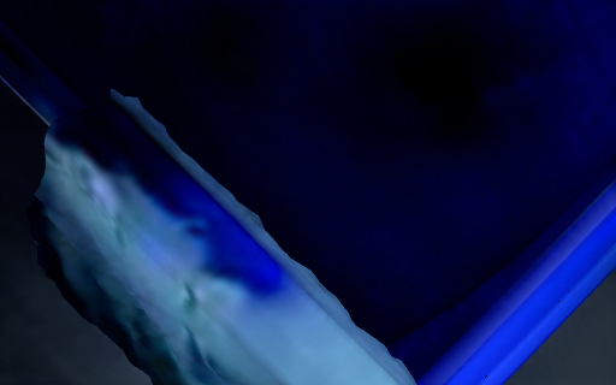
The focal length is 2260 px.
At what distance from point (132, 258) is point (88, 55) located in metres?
0.277

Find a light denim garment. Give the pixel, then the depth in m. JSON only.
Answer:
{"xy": [147, 231], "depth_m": 1.255}

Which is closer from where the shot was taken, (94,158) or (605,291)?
(94,158)

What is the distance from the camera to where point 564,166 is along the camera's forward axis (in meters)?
1.605

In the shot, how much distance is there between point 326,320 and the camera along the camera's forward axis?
1247 mm

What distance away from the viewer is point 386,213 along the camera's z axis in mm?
1557

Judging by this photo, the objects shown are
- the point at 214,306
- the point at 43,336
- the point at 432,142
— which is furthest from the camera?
the point at 43,336

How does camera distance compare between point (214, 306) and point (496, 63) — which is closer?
point (214, 306)

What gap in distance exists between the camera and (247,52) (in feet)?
4.930

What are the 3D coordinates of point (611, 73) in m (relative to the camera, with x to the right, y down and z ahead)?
(0.217, -0.085, 1.613)

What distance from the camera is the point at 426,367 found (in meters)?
1.644

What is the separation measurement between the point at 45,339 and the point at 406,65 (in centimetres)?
35.0

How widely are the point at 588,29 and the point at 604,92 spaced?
4.6 cm

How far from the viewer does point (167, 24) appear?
1.480m

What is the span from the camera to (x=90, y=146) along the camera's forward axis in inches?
49.48

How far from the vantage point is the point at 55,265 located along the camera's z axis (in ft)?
4.825

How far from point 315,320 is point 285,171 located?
29.0 cm

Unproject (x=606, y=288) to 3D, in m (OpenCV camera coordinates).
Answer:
(0.222, 0.071, 1.677)
